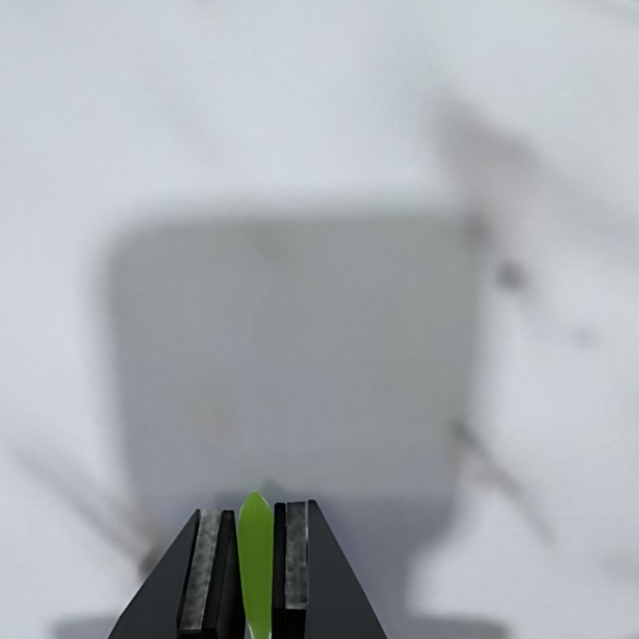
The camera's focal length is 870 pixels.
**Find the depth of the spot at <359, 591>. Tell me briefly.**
Somewhere near 11.3 centimeters.

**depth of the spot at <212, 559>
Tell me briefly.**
Roughly 11.8 centimeters.

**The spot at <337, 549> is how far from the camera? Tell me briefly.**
Estimated at 12.0 centimeters.

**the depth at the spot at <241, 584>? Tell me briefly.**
Somewhere near 13.4 centimeters.

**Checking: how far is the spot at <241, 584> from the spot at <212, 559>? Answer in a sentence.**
They're about 1.8 centimeters apart.

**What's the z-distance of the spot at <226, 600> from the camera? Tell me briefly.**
Depth: 11.9 centimeters.

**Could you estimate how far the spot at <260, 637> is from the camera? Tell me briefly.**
Roughly 14.0 centimeters from the viewpoint.

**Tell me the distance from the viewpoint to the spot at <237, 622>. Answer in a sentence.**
I'd say 13.0 centimeters.

